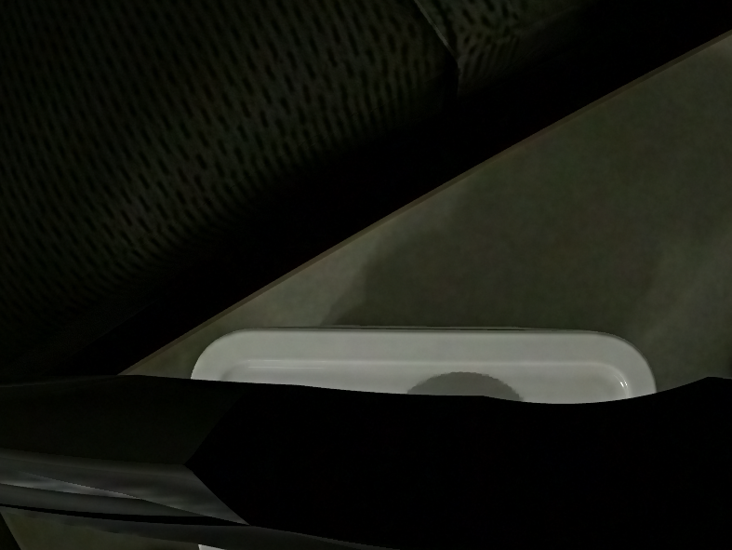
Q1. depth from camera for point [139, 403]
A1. 1.8 centimeters

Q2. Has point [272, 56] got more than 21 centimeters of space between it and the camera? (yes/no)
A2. Yes

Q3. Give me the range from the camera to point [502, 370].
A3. 17.5 centimeters

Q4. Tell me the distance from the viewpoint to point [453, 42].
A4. 41.4 centimeters

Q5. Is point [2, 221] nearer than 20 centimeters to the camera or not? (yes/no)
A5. No

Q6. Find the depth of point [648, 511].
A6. 1.5 centimeters

